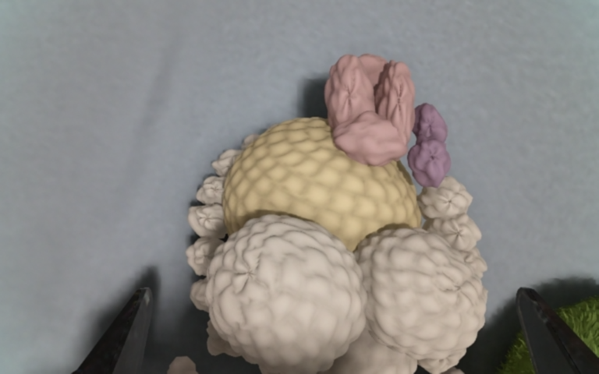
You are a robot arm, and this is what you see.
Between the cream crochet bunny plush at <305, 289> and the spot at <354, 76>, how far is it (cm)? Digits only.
5.3
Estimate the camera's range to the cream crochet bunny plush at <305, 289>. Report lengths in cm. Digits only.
10.0
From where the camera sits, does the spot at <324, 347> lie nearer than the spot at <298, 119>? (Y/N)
Y
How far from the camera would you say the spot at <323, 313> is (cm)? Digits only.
10.1
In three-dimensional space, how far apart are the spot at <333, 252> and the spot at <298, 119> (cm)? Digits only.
4.6
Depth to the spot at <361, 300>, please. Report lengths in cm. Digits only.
10.8
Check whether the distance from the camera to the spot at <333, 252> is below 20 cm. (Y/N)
Y
